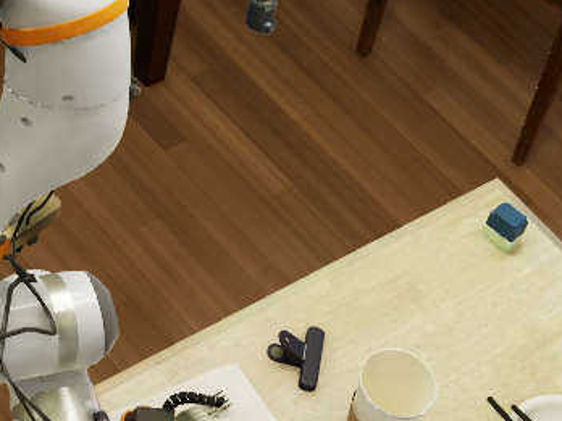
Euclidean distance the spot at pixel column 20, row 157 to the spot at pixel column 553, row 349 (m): 0.81
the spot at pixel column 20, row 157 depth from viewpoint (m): 1.47
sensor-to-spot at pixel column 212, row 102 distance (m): 3.48
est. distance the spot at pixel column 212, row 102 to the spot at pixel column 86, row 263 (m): 0.51
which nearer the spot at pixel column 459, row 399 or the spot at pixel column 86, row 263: spot at pixel column 459, row 399
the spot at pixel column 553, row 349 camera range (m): 2.03
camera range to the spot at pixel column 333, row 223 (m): 3.32
